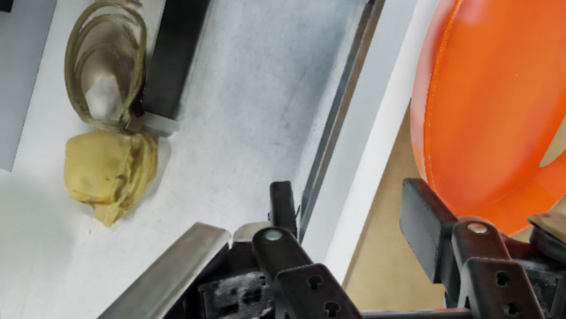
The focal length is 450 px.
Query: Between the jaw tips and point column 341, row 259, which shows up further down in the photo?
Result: In the photo, point column 341, row 259 appears further down.
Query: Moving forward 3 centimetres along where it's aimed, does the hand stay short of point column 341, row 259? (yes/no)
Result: Yes.
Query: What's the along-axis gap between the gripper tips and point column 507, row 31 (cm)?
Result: Estimated 8.2 centimetres.
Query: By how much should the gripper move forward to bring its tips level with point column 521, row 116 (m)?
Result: Around 0.098 metres forward.
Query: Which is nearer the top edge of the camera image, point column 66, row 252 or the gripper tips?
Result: The gripper tips are nearer the top of the camera image than point column 66, row 252.
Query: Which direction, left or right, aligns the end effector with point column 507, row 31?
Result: I'm going with right.
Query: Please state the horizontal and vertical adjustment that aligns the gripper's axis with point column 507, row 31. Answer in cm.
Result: Move 9.5 centimetres right and 5.7 centimetres up.
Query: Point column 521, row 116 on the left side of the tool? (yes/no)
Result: No.
